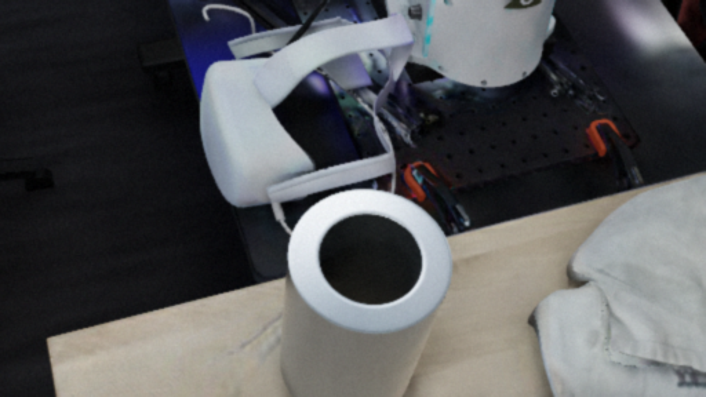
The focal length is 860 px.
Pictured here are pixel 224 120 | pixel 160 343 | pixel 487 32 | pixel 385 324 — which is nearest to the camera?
pixel 385 324

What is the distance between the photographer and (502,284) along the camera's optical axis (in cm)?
69.3

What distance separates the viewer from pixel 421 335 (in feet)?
1.716

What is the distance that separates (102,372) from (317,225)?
21.4 cm

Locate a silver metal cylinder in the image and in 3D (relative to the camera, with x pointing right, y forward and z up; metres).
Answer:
(401, 269), at (0.032, 0.565, -0.047)

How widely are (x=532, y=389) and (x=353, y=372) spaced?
0.176 meters

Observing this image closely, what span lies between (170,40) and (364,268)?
132.9cm

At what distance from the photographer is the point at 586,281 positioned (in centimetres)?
70.3

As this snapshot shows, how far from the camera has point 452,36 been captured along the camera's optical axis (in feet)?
2.831

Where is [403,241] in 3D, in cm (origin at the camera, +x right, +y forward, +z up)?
(3.2, 54.4, -2.8)

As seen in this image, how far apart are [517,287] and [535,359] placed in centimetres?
6.2

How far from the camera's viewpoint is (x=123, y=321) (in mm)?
641

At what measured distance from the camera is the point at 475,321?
67.2 cm

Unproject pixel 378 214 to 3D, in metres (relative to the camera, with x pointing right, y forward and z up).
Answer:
(0.016, 0.535, -0.010)

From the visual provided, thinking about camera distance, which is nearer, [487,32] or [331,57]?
[331,57]

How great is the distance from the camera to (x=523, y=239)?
2.362 ft

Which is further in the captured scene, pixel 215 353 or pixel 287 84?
pixel 287 84

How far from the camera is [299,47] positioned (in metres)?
0.799
